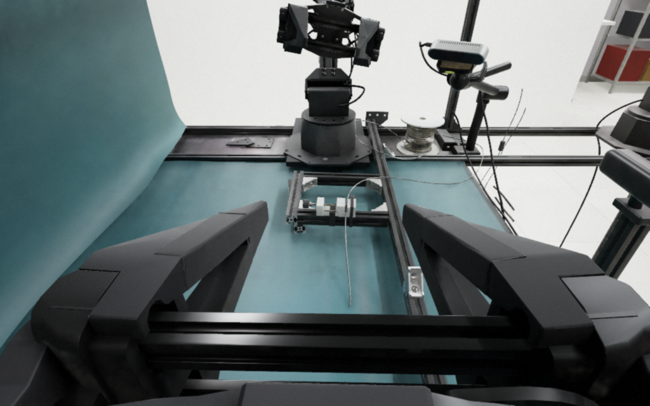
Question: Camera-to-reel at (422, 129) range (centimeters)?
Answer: 82.6

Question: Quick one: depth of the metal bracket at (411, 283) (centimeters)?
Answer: 45.6

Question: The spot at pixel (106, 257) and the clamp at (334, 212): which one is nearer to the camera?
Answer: spot at pixel (106, 257)

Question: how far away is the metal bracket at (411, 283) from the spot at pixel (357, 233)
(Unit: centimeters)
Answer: 16.8

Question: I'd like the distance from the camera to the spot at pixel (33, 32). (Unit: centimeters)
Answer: 51.1

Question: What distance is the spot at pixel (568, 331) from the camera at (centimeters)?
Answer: 7.3

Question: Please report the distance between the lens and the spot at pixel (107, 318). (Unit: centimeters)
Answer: 7.6

